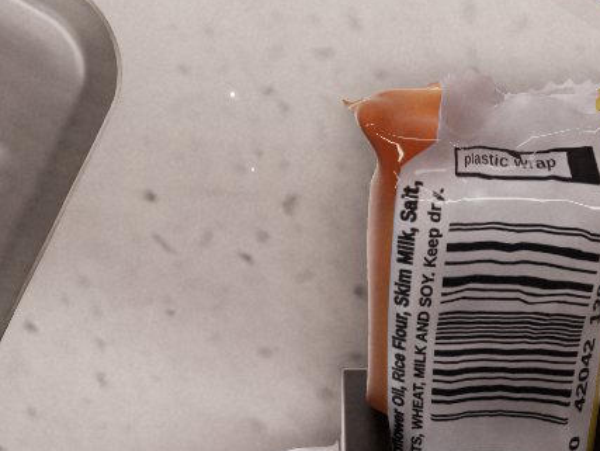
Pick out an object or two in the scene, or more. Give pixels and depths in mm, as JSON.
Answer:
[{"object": "snack bar", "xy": [470, 270], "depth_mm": 134}]

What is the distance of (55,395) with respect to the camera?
168 millimetres

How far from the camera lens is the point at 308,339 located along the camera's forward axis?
16.4 centimetres

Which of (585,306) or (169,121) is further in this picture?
(169,121)

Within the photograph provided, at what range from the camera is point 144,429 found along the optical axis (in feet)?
0.556

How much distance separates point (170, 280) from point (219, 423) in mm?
29

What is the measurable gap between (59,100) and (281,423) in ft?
0.227

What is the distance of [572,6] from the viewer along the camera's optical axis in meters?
0.149

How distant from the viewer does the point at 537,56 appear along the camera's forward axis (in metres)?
0.151

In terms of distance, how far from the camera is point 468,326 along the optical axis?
136 millimetres

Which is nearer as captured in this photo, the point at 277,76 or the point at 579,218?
the point at 579,218

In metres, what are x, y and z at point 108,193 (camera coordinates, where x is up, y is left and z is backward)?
(0.005, 0.033, -0.159)

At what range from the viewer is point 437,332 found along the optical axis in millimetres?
137

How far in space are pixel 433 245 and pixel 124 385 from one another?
0.219 feet

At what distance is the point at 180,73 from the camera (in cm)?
15.4

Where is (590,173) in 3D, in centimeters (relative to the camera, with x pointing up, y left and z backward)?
(0.8, -4.2, -13.0)

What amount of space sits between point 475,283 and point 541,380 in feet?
0.061
